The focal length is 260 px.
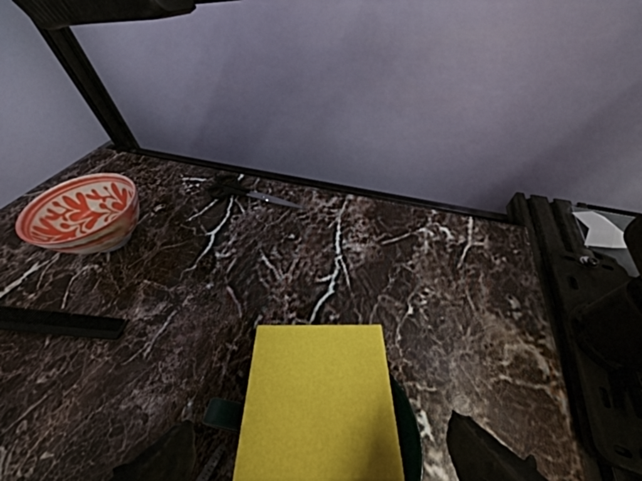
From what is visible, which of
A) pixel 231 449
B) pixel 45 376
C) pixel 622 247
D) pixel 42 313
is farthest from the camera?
pixel 622 247

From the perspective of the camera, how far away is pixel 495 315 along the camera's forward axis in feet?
0.865

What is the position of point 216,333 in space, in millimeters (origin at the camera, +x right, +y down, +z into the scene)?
(-102, 91, 256)

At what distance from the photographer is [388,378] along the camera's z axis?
0.415 ft

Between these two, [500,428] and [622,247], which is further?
[622,247]

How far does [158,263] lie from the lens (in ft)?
1.016

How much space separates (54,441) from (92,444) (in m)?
0.031

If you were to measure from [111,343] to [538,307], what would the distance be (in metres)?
0.425

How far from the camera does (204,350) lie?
24.6cm

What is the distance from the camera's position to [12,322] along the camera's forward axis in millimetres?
261

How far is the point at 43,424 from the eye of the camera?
210mm

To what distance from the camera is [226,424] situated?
0.147m

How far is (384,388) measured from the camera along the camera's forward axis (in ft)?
0.405

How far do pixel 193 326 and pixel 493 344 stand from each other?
29.0 centimetres

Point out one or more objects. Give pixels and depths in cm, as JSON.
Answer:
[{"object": "black comb", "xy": [24, 319], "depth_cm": 26.4}, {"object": "black handled scissors", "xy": [239, 190], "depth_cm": 39.0}]

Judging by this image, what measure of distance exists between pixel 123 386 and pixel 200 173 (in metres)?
0.309

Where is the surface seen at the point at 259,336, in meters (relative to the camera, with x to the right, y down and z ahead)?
(-0.033, 0.051, 0.140)

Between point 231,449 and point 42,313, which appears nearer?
point 231,449
